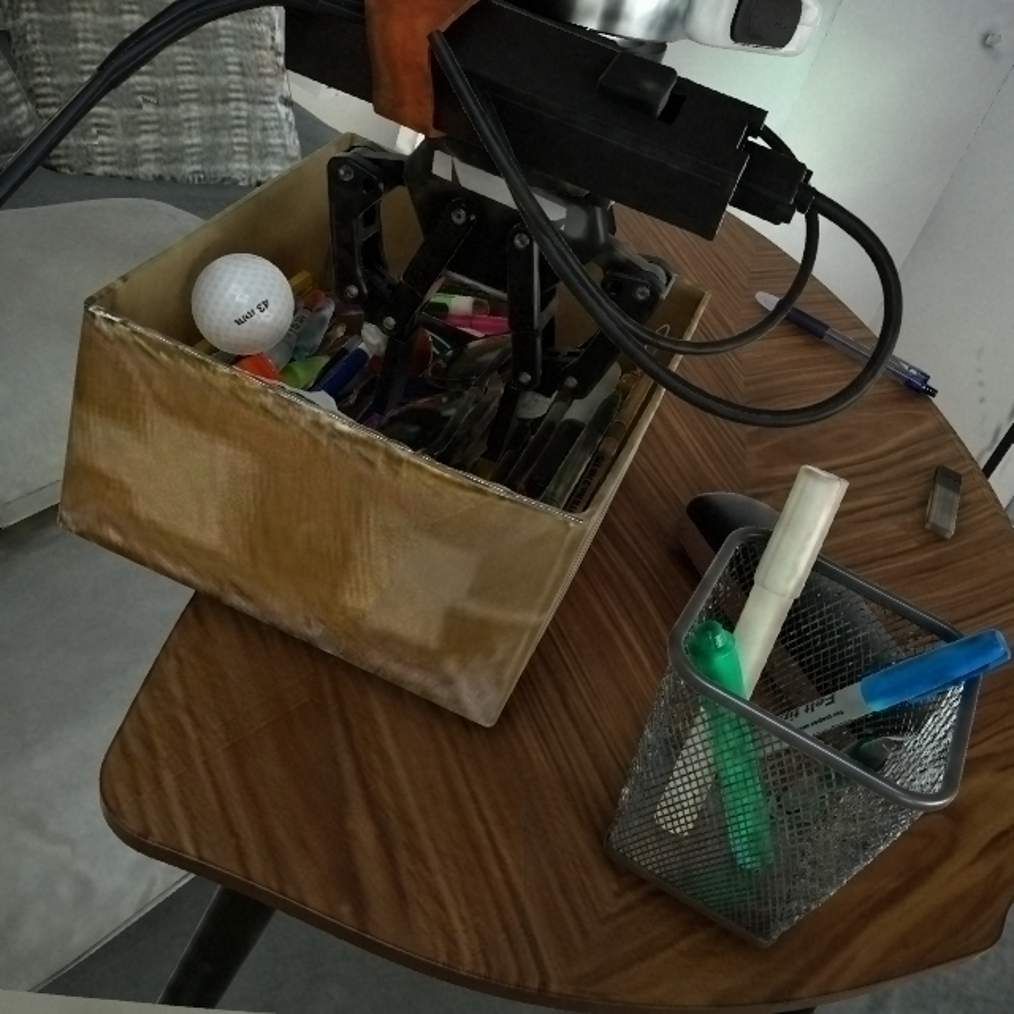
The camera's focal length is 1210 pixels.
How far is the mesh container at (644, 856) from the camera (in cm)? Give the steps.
Physical span: about 13.6 cm
Edges: (706, 915), (880, 586)
Span in the image = sqrt((880 - 706)^2 + (915 - 586)^2) = 372 px
Depth = focal length * physical span / span in the image = 1210 * 13.6 / 372 = 44.2 cm
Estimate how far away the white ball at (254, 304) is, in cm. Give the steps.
Physical span: about 4.2 cm
Edges: (192, 304), (294, 304)
Span in the image = 294 - 192 = 102 px
Depth = focal length * physical span / span in the image = 1210 * 4.2 / 102 = 49.8 cm
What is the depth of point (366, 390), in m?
0.545
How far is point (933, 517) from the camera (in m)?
0.695
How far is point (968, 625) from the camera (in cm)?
63.2
